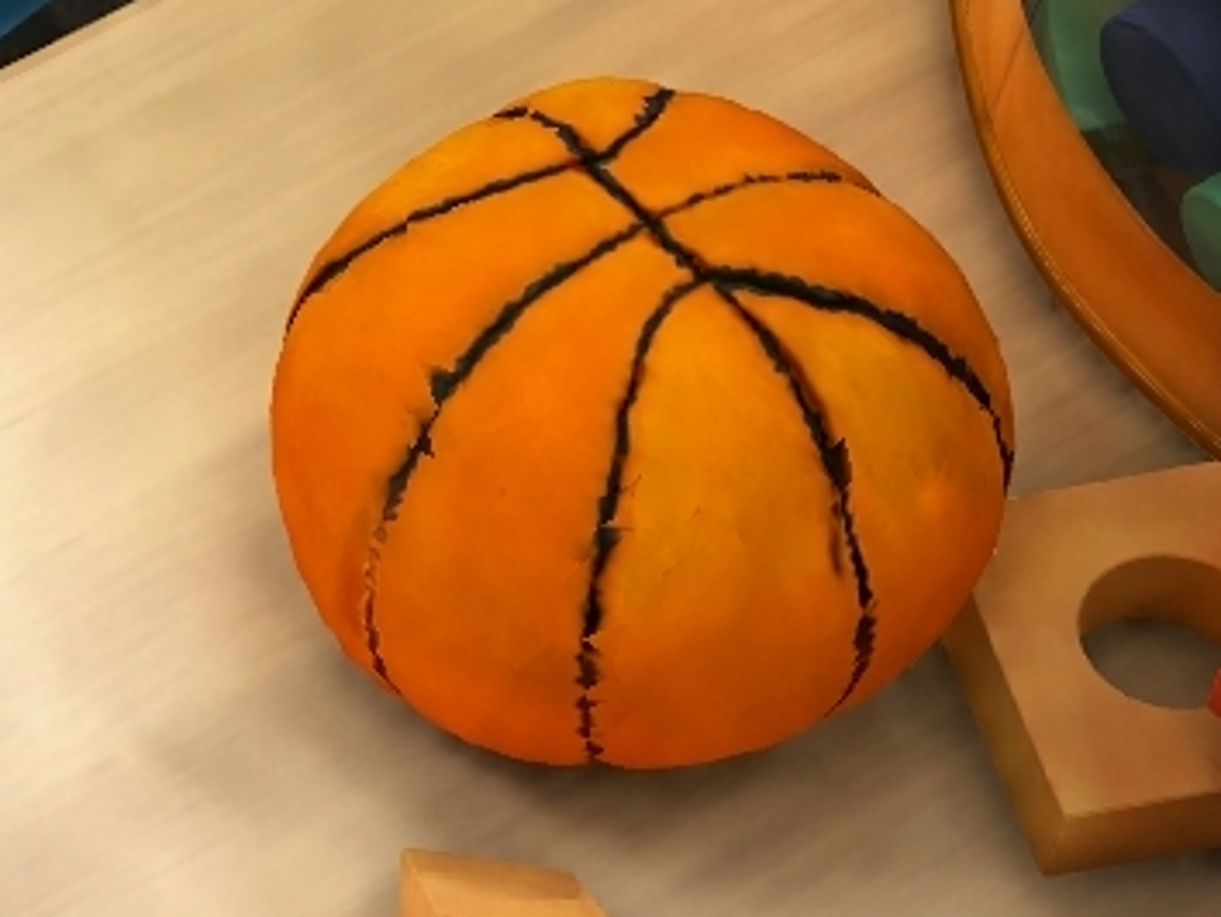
**Question:** What's the actual width of the orange ball? Give it in feet. Number only.
**Answer:** 0.5

**Question:** Along the viewing direction, how far away is the orange ball? Give it in feet. Number only.
**Answer:** 4.7

